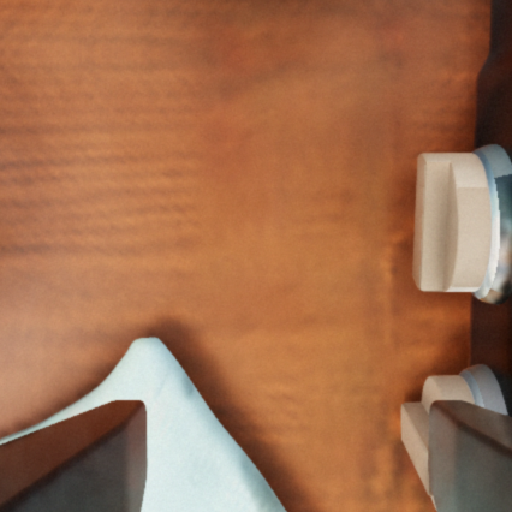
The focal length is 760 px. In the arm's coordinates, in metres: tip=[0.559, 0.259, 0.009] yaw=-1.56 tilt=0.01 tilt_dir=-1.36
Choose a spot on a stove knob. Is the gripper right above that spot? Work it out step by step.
Stove knob: pixel (444, 262)
Going straight down, the gripper lands at: (272, 296)
Gap right in the picture ≈ 0.035 m
Gap up in the picture ≈ 0.012 m
Picture right, in the arm's axes = (cos(yaw), sin(yaw)) = (cos(-1.56), sin(-1.56)) = (0.011, -1.000)
Picture up, in the arm's axes = (-sin(yaw), cos(yaw)) = (1.000, 0.011)
Move = gap right · picture right + gap up · picture up = 0.035 · (0.011, -1.000) + 0.012 · (1.000, 0.011) = (0.012, -0.035) m
Target = tip + move = (0.559, 0.259) + (0.012, -0.035) = (0.571, 0.224) m
Distance to move = √(0.012² + (-0.035)²) = 0.037 m
Lined up (within 0.02 m)? 0.037 ≥ 0.02, so no
